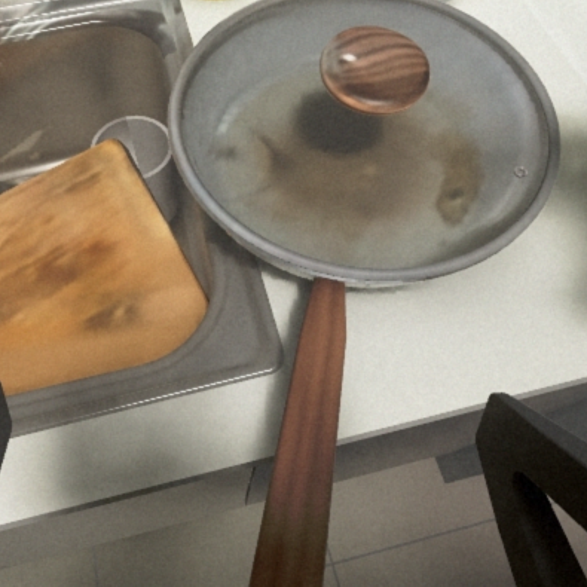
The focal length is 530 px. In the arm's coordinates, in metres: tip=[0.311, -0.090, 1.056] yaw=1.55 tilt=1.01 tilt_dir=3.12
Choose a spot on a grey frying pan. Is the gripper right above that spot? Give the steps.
Grey frying pan: pixel (306, 436)
Spot straight below the gripper: (235, 526)
Gap right in the picture ≈ 0.031 m
Gap up in the picture ≈ 0.018 m
Picture right, in the arm's axes = (cos(yaw), sin(yaw)) = (cos(1.55), sin(1.55)) = (0.021, 1.000)
Picture up, in the arm's axes = (-sin(yaw), cos(yaw)) = (-1.000, 0.021)
Move = gap right * picture right + gap up * picture up = 0.031 * (0.021, 1.000) + 0.018 * (-1.000, 0.021) = (-0.017, 0.031) m
New position = tip + move = (0.311, -0.090) + (-0.017, 0.031) = (0.294, -0.059) m
Distance to move = sqrt((-0.017)^2 + 0.031^2) = 0.035 m
Lined up (within 0.02 m)? 0.035 >= 0.02, so no
